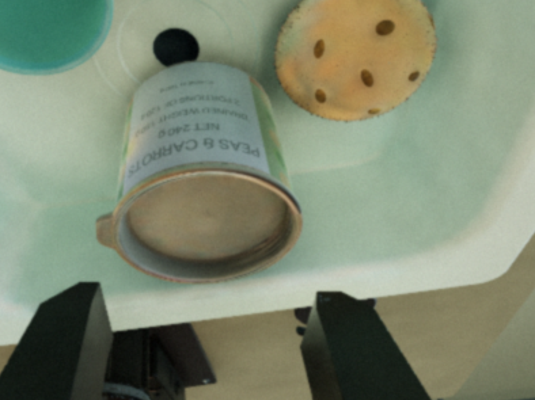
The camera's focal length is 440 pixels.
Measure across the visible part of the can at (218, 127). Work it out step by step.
Real size: about 5.6 cm
Endpoints: (123, 134), (275, 124)
Size in the image = sqrt((275 - 123)^2 + (134 - 124)^2) = 152 px
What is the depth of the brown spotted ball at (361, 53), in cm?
15.3
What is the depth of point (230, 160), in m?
0.130
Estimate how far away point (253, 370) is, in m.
0.526
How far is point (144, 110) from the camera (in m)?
0.159
